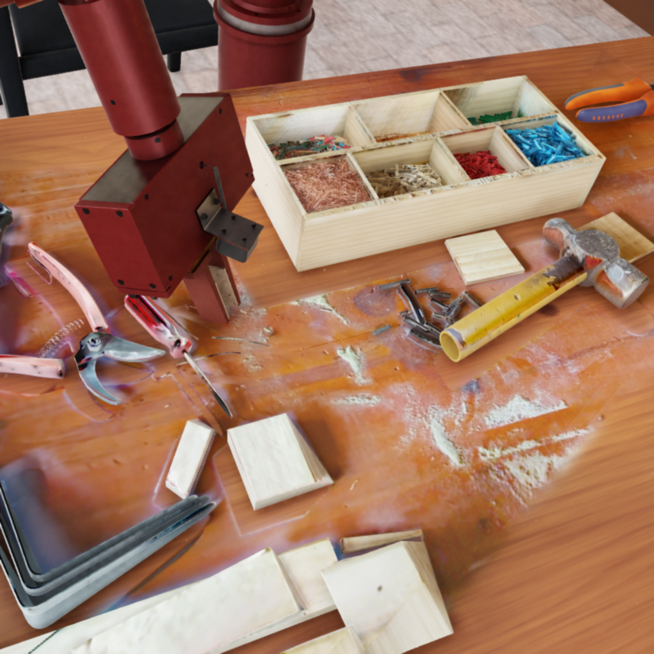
What's the actual width across the light wood block seen at (274, 466)? Reply in plain English.
From the image, the width of the light wood block seen at (274, 466) is estimated at 5.3 centimeters.
What is the distance between the pruning shears seen at (103, 342) and the angle bracket seen at (77, 594), measured point to point? Reply in plain English.
The pruning shears seen at (103, 342) and the angle bracket seen at (77, 594) are 19.1 centimeters apart.
Estimate depth: the light wood block seen at (274, 466). Reply in plain English.
The camera sees the light wood block seen at (274, 466) at a depth of 52.9 centimeters.
What distance is the wooden compartment box seen at (554, 193) from the camera at? Reply in plain English.
From where the picture was taken, the wooden compartment box seen at (554, 193) is about 73.8 centimeters away.
